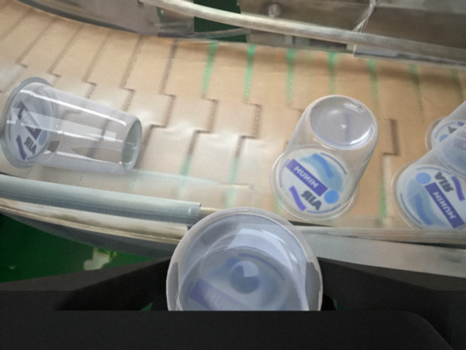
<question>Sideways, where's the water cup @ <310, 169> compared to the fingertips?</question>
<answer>Something like 1.7 inches right.</answer>
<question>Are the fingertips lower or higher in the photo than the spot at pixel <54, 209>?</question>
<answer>In the photo, the fingertips appear lower than the spot at pixel <54, 209>.</answer>
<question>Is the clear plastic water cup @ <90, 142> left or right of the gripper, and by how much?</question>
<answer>For the clear plastic water cup @ <90, 142>: 3.9 inches left.</answer>
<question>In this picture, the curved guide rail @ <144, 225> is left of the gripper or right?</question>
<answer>Looks like left.</answer>
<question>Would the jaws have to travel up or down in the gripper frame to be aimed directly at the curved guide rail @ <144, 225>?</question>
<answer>For pointing at the curved guide rail @ <144, 225>, the required vertical shift in the tool frame is down.</answer>
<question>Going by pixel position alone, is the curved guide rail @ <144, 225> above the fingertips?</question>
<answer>Yes.</answer>
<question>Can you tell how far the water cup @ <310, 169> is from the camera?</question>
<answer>8.1 inches, roughly.</answer>
